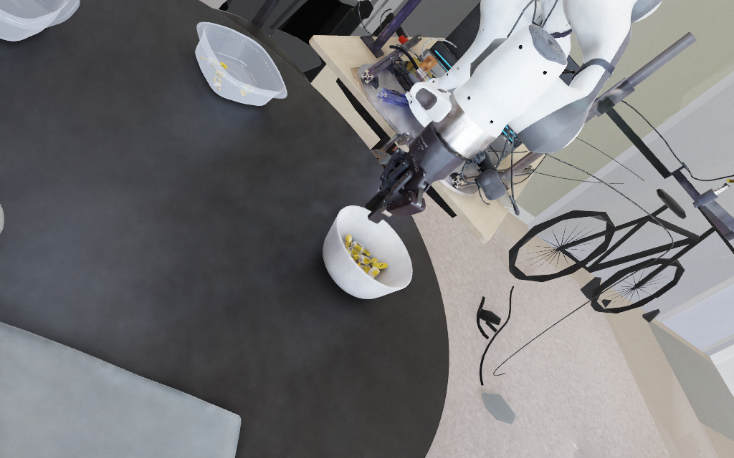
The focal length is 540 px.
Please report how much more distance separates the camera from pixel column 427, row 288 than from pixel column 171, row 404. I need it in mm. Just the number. 518
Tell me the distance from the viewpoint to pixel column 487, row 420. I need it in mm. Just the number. 2245
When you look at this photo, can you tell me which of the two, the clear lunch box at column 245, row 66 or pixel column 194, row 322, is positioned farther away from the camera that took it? clear lunch box at column 245, row 66
